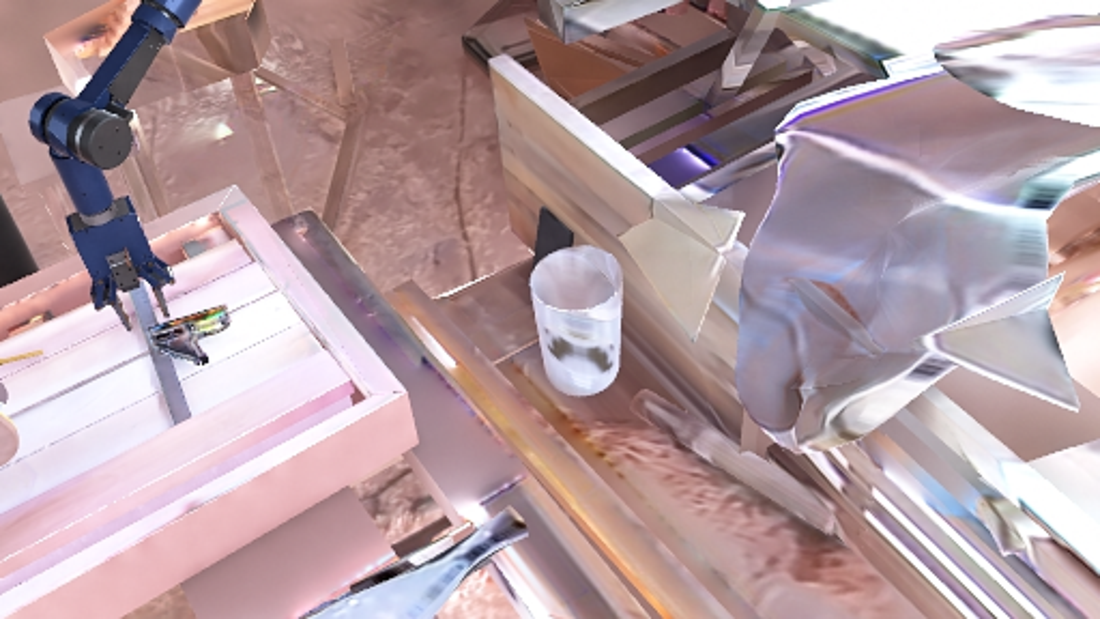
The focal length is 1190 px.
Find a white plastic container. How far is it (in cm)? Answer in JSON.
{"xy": [574, 284], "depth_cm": 174.9}
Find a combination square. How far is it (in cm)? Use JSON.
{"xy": [166, 344], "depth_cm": 158.7}
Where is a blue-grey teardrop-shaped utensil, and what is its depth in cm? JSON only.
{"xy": [443, 570], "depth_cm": 139.4}
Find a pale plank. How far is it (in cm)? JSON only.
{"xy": [59, 372], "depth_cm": 157.4}
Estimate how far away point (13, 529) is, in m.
1.367
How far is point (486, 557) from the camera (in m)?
1.425
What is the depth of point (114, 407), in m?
1.529
